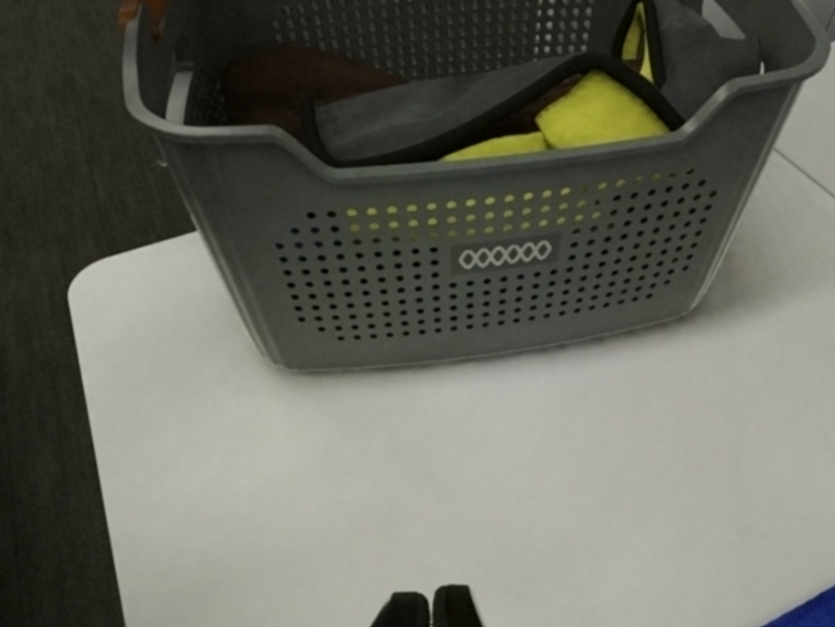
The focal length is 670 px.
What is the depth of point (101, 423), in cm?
43.3
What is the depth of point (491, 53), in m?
0.56
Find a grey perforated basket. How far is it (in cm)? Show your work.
Location: (241, 213)
Opposite edges: (176, 185), (757, 185)
Apparent span = 757 - 176 = 581 px
Physical span ≈ 31.5 cm
Depth = focal length × physical span / apparent span = 670 × 31.5 / 581 = 36.3 cm
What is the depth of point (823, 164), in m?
0.60
